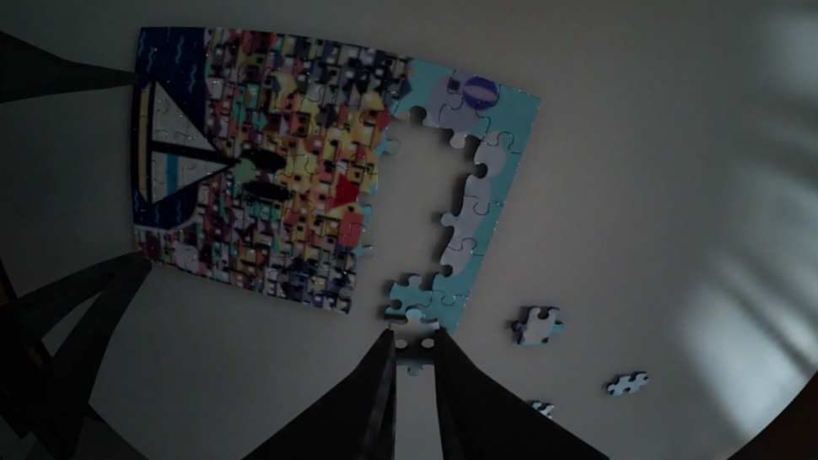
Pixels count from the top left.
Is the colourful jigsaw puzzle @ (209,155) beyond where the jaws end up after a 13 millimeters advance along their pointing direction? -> Yes.
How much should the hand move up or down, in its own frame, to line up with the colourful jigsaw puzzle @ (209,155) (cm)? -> It's 6.1 centimeters up.
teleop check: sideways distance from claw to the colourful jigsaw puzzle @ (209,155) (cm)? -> That's 7.2 centimeters to the left.
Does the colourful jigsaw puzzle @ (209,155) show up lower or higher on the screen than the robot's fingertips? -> The colourful jigsaw puzzle @ (209,155) is higher in the picture.
